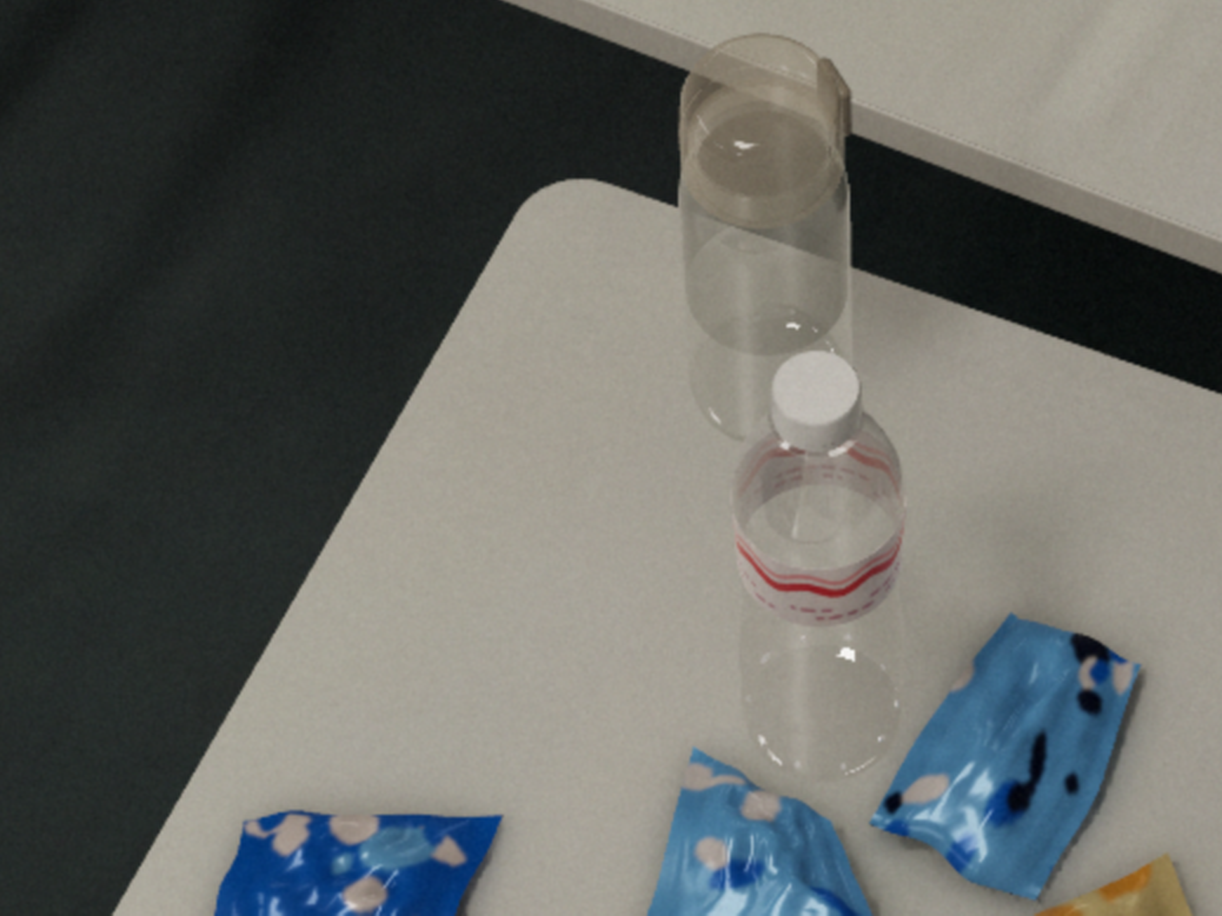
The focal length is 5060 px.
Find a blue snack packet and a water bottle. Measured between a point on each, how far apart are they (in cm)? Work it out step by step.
Blue snack packet: at (971, 794), depth ≈ 186.4 cm
Water bottle: at (797, 684), depth ≈ 182.6 cm
Offset across the image ≈ 7.8 cm
Depth offset = 186.4 − 182.6 = 3.8 cm
Straight-line distance = √(offset across the image² + depth offset²) = √(7.8² + 3.8²) = 8.7 cm
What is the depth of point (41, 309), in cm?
291.8
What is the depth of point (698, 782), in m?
1.883
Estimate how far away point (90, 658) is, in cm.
279.2
